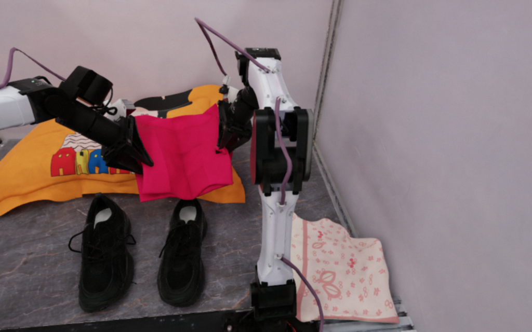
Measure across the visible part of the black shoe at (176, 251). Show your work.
Actual span ≈ 9.1 cm
Edges: (161, 250), (201, 253)
Apparent span = sqrt((201 - 161)^2 + (253 - 250)^2) = 40 px
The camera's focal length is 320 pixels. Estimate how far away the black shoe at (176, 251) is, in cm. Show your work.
Distance = focal length * actual span / apparent span = 320 * 9.1 / 40 = 72.8 cm
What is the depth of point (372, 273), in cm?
76.9
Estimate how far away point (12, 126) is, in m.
0.525
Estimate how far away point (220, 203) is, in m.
0.968
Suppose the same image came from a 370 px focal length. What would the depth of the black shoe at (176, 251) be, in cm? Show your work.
Distance = focal length * actual span / apparent span = 370 * 9.1 / 40 = 84.2 cm
